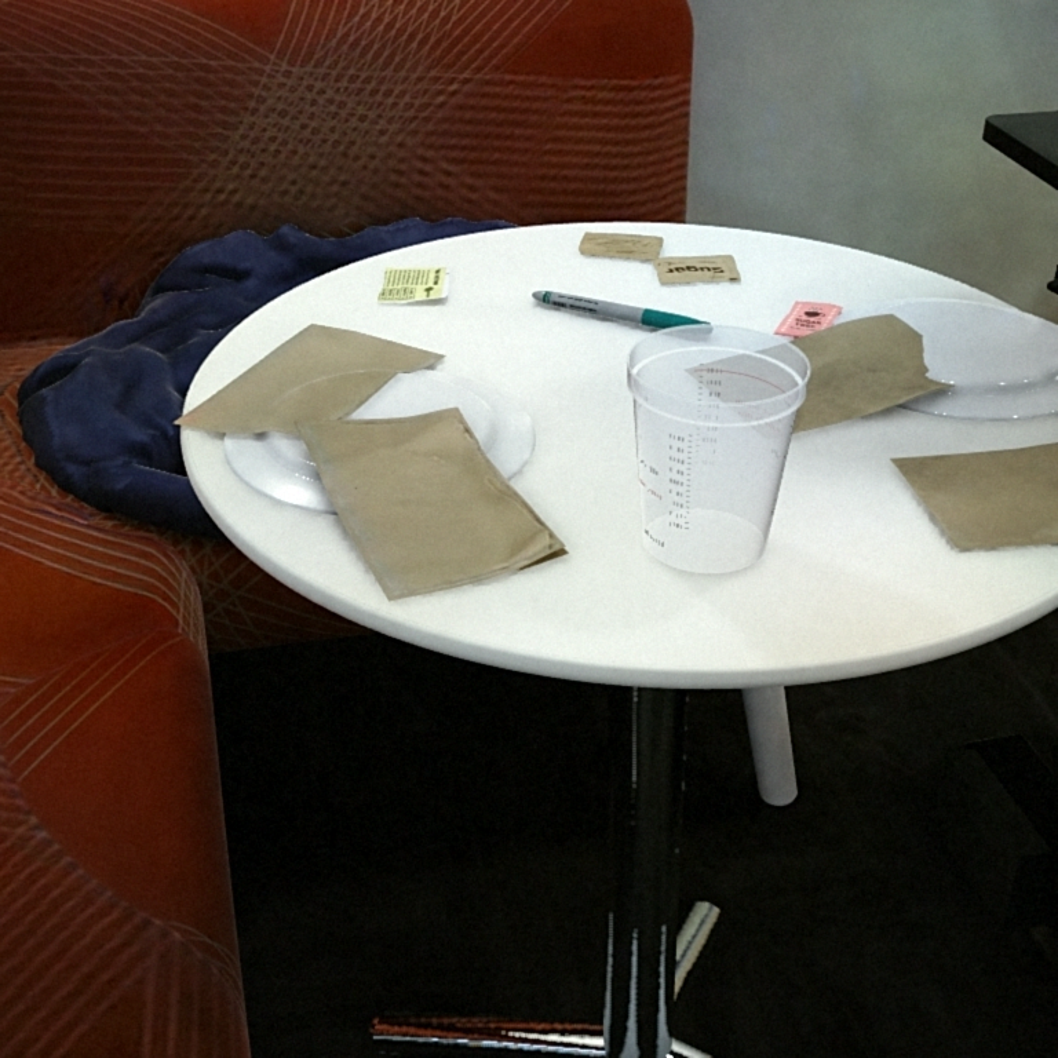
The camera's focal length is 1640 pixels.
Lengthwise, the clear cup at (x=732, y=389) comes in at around one hundred thirty-six millimetres.
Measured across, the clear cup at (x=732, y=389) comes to seventy-eight millimetres.
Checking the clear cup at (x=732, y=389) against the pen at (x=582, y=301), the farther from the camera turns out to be the pen.
